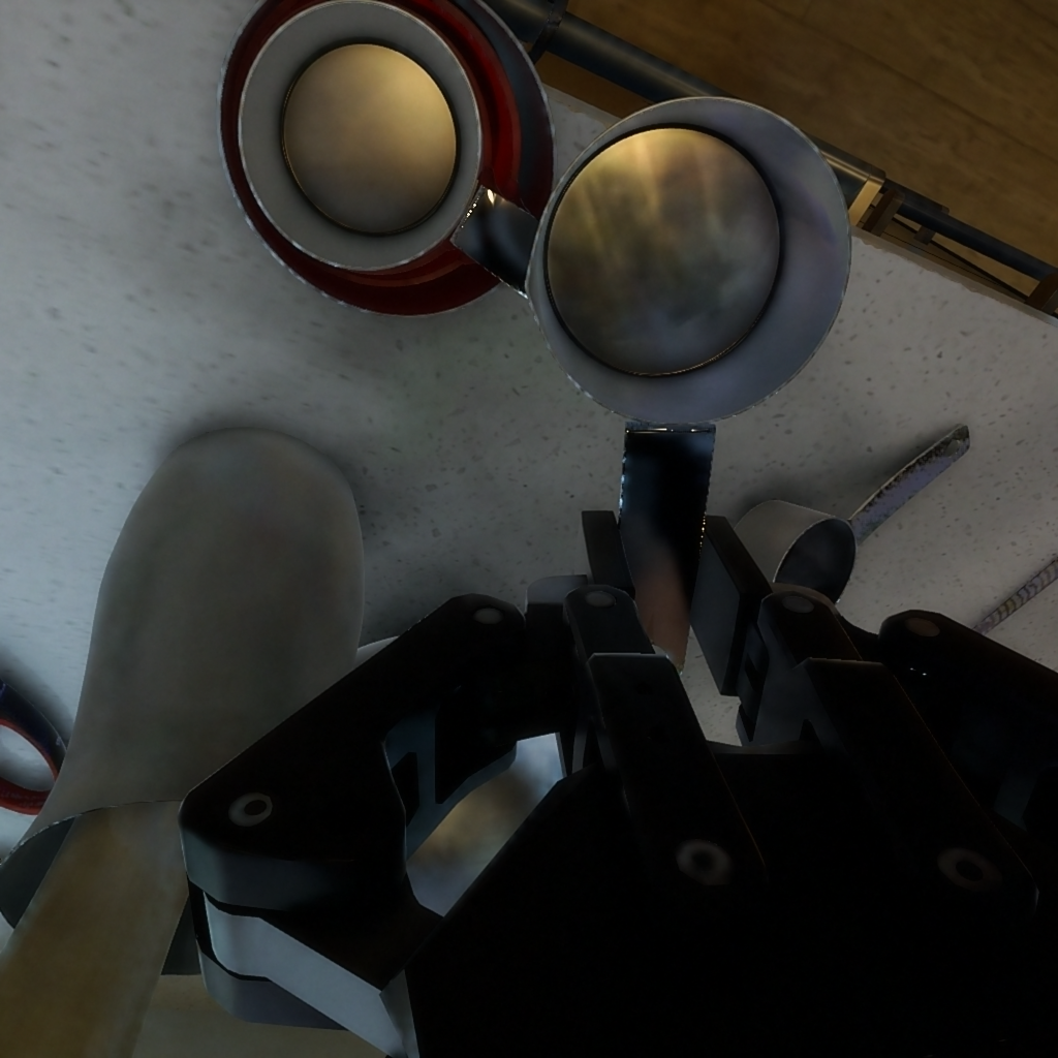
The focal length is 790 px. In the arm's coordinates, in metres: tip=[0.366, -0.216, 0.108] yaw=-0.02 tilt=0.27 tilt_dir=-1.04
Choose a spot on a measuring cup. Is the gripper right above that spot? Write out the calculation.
Measuring cup: at (347, 116)
Where the gripper would land: (541, 308)
Error right in the image: about -0.062 m
Error up in the image: about 0.064 m
Image right, in the arm's axes = (cos(yaw), sin(yaw)) = (cos(-0.02), sin(-0.02)) = (1.000, -0.020)
Image up, in the arm's axes = (-sin(yaw), cos(yaw)) = (0.020, 1.000)
Move = error right * image right + error up * image up = -0.062 * (1.000, -0.020) + 0.064 * (0.020, 1.000) = (-0.061, 0.065) m
Target = tip + move = (0.366, -0.216) + (-0.061, 0.065) = (0.305, -0.151) m
Distance to move = sqrt((-0.061)^2 + 0.065^2) = 0.089 m
Lined up (within 0.02 m)? 0.089 >= 0.02, so no
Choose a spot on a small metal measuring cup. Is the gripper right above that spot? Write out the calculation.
Small metal measuring cup: at (786, 540)
Where the gripper would land: (541, 308)
Error right in the image: about 0.101 m
Error up in the image: about -0.083 m
Image right, in the arm's axes = (cos(yaw), sin(yaw)) = (cos(-0.02), sin(-0.02)) = (1.000, -0.020)
Image up, in the arm's axes = (-sin(yaw), cos(yaw)) = (0.020, 1.000)
Move = error right * image right + error up * image up = 0.101 * (1.000, -0.020) + (-0.083) * (0.020, 1.000) = (0.099, -0.085) m
Target = tip + move = (0.366, -0.216) + (0.099, -0.085) = (0.465, -0.301) m
Distance to move = sqrt(0.099^2 + (-0.085)^2) = 0.130 m
Lined up (within 0.02 m)? 0.130 >= 0.02, so no
